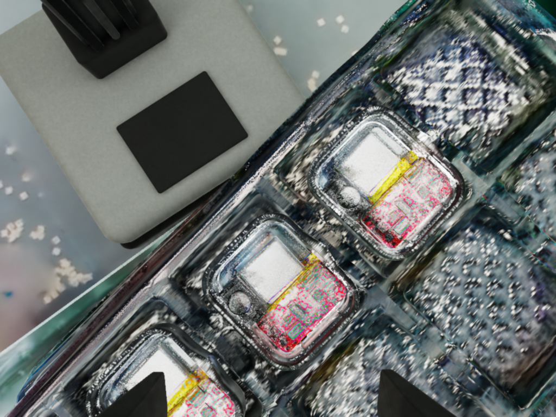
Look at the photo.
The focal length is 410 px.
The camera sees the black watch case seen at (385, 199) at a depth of one hundred thirty-five millimetres.
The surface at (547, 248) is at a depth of one hundred thirty-nine millimetres.
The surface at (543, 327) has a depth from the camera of one hundred thirty-eight millimetres.
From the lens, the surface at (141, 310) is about one hundred thirty-five millimetres away.
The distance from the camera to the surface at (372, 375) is one hundred thirty-seven millimetres.
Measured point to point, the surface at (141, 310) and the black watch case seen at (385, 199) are eighty-eight millimetres apart.
